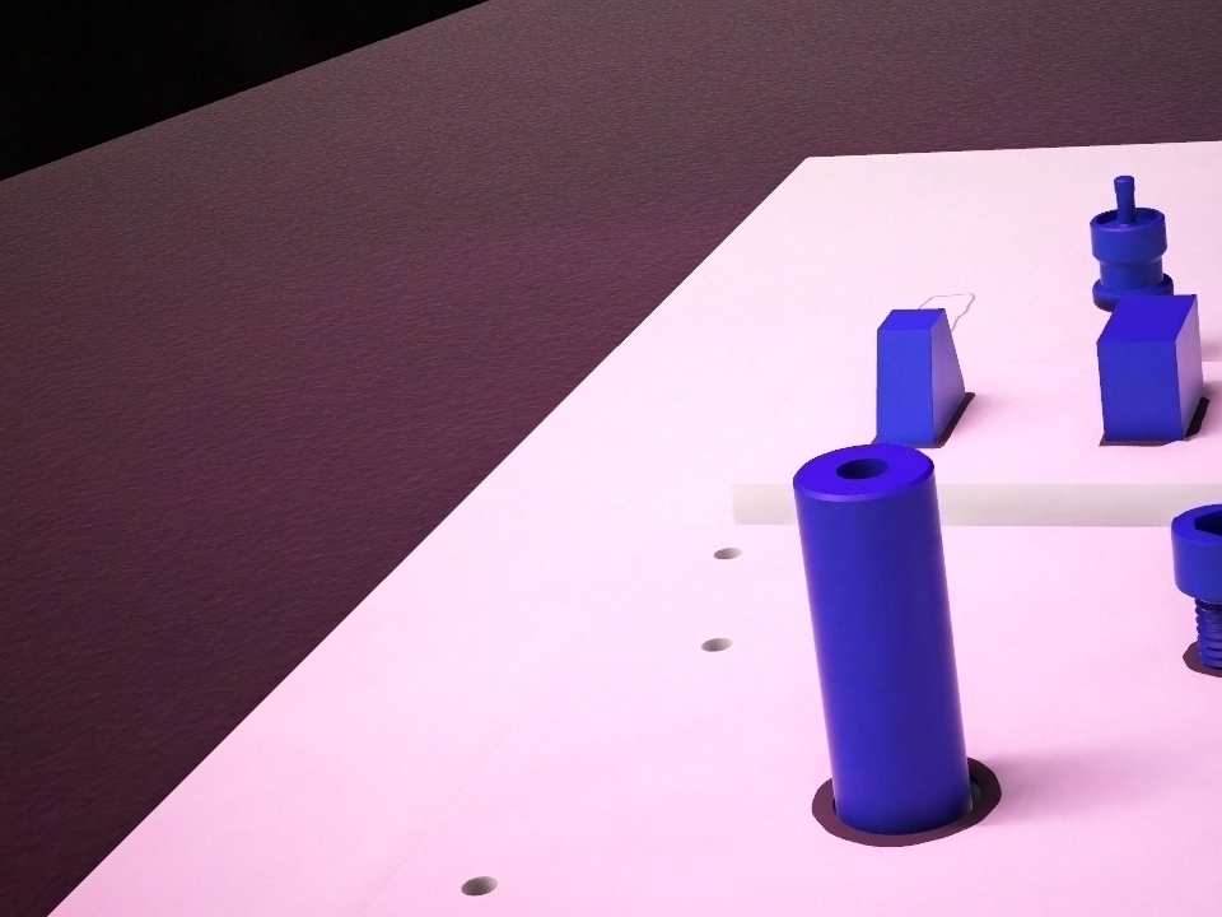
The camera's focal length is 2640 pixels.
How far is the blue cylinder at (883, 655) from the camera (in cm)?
29.6
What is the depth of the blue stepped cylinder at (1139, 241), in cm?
41.7
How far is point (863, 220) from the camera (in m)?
0.553
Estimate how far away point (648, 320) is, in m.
0.508
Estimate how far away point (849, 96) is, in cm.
68.3
